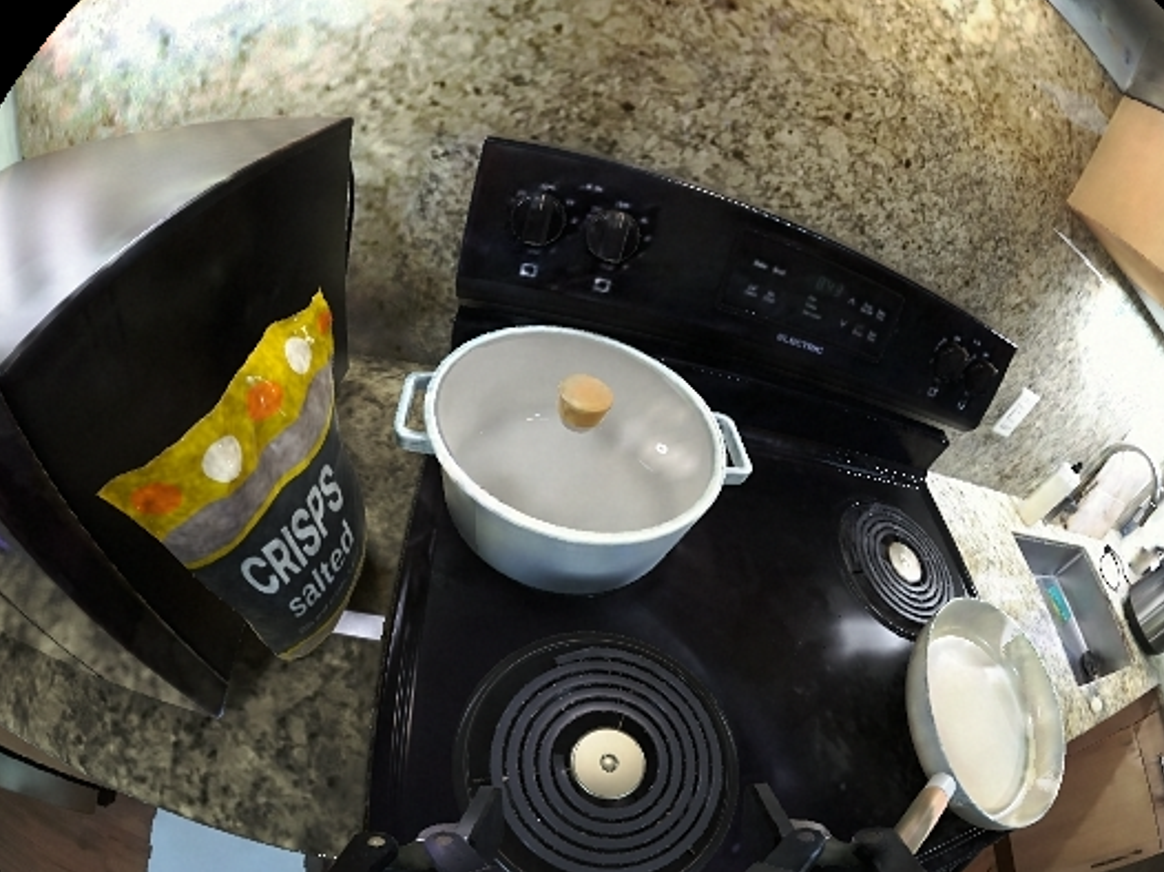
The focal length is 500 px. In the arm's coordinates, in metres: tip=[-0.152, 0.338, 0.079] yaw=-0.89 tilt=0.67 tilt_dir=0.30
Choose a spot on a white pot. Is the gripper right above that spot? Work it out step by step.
White pot: pixel (476, 527)
Spot straight below the gripper: (546, 818)
Gap right in the image ≈ -0.077 m
Gap up in the image ≈ 0.197 m
Image right, in the arm's axes = (cos(yaw), sin(yaw)) = (cos(-0.89), sin(-0.89)) = (0.629, -0.777)
Image up, in the arm's axes = (-sin(yaw), cos(yaw)) = (0.777, 0.629)
Move = gap right × image right + gap up × image up = -0.077 × (0.629, -0.777) + 0.197 × (0.777, 0.629) = (0.105, 0.184) m
New position = tip + move = (-0.152, 0.338) + (0.105, 0.184) = (-0.047, 0.522) m
Distance to move = √(0.105² + 0.184²) = 0.212 m
Lined up (within 0.02 m)? 0.212 ≥ 0.02, so no
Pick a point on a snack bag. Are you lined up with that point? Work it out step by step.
Snack bag: pixel (231, 488)
Spot straight below the gripper: (546, 818)
Gap right in the image ≈ -0.205 m
Gap up in the image ≈ 0.113 m
Image right, in the arm's axes = (cos(yaw), sin(yaw)) = (cos(-0.89), sin(-0.89)) = (0.629, -0.777)
Image up, in the arm's axes = (-sin(yaw), cos(yaw)) = (0.777, 0.629)
Move = gap right × image right + gap up × image up = -0.205 × (0.629, -0.777) + 0.113 × (0.777, 0.629) = (-0.041, 0.230) m
New position = tip + move = (-0.152, 0.338) + (-0.041, 0.230) = (-0.193, 0.568) m
Distance to move = √((-0.041)² + 0.230²) = 0.234 m
Lined up (within 0.02 m)? 0.234 ≥ 0.02, so no
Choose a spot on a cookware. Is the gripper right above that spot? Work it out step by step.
Cookware: pixel (651, 443)
Spot straight below the gripper: (546, 818)
Gap right in the image ≈ 0.045 m
Gap up in the image ≈ 0.269 m
Image right, in the arm's axes = (cos(yaw), sin(yaw)) = (cos(-0.89), sin(-0.89)) = (0.629, -0.777)
Image up, in the arm's axes = (-sin(yaw), cos(yaw)) = (0.777, 0.629)
Move = gap right × image right + gap up × image up = 0.045 × (0.629, -0.777) + 0.269 × (0.777, 0.629) = (0.237, 0.134) m
New position = tip + move = (-0.152, 0.338) + (0.237, 0.134) = (0.085, 0.472) m
Distance to move = √(0.237² + 0.134²) = 0.272 m
Lined up (within 0.02 m)? 0.272 ≥ 0.02, so no
